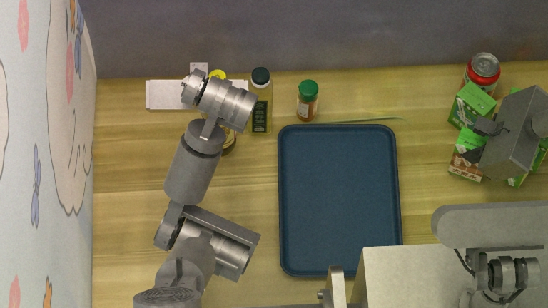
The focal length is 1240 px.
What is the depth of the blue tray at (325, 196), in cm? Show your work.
Actual size ≈ 21.7 cm
Opposite edges: (278, 201), (400, 199)
Apparent size = √((400 - 278)² + (201 - 199)²) = 122 px
Distance from the camera = focal length · actual size / apparent size = 1240 · 21.7 / 122 = 220.6 cm
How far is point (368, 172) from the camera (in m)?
2.25
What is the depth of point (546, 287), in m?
1.49
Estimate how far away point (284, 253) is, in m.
2.17
